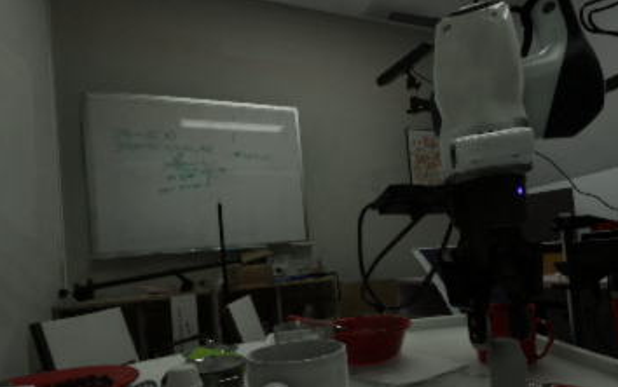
The spot at pixel (x=114, y=379) vs the grey shaker at (x=508, y=382), which is nearer the lens?
grey shaker at (x=508, y=382)
Which one is more in the foreground, the spot at pixel (x=32, y=319) or the spot at pixel (x=524, y=54)?
spot at pixel (x=524, y=54)
Out of the spot at pixel (x=439, y=189) and the spot at pixel (x=454, y=276), which is closer in?
spot at pixel (x=454, y=276)
Okay, the spot at pixel (x=315, y=379) versus the spot at pixel (x=556, y=368): which one's closer to the camera?
spot at pixel (x=315, y=379)
Tell me how far it is between the spot at pixel (x=524, y=54) and the grey shaker at (x=508, y=382). Report lengths in cm.
39.2
